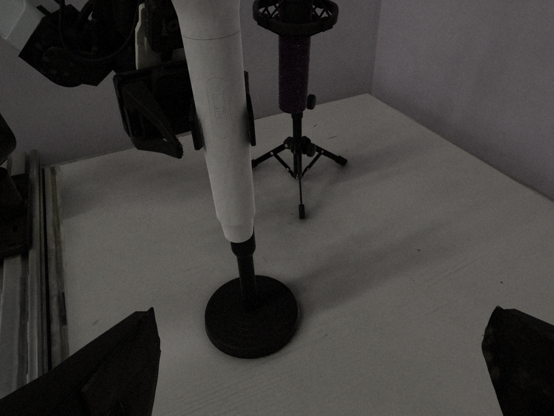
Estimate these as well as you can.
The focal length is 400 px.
Please report the distance between the lens and the white microphone at [216, 111]. Tell me briefly.
Around 25.3 cm.

Tell me: the spot at [500, 171] or the purple glitter microphone at [296, 44], which is nearer the camera? Tell me briefly.
The purple glitter microphone at [296, 44], I think.

How far apart, point to point, are the white microphone at [216, 111] and the black tripod stand at [292, 12]? Tell me briefly.
Around 23.8 cm.

Distance of the spot at [219, 267] from the lens? Answer in a sentence.
That's 54.7 cm.

nearer the camera? the black tripod stand at [292, 12] or the spot at [165, 0]
Answer in a sentence.
That's the spot at [165, 0].

If you stretched a string from the purple glitter microphone at [296, 44] straight to the spot at [500, 171], how long would it be? Tell me briefly.
Around 48.3 cm, point to point.

Along the viewing direction, how far away is the spot at [328, 359]? Tell me briefly.
43.3 cm.

Any idea how far the spot at [1, 4] is from the spot at [301, 362]? Tell me briefly.
approx 48.1 cm

